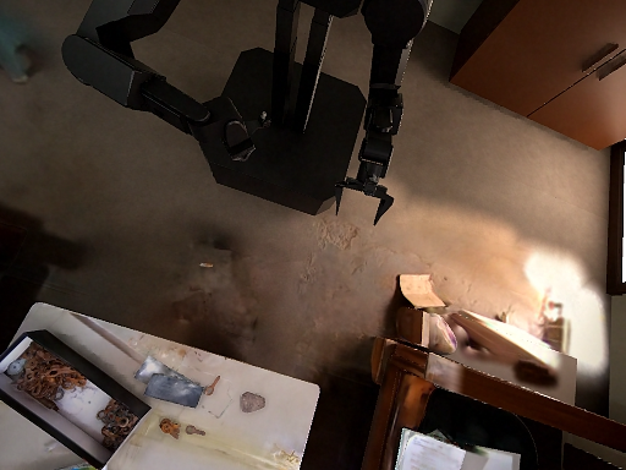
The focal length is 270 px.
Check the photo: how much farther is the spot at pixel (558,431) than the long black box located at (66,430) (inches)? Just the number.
15.6

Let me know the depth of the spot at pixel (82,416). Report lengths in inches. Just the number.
26.0

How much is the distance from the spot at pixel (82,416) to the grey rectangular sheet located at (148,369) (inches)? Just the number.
6.6

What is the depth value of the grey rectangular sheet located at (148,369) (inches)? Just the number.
28.0

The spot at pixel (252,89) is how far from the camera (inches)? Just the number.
45.8

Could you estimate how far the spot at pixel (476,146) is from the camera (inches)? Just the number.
64.6

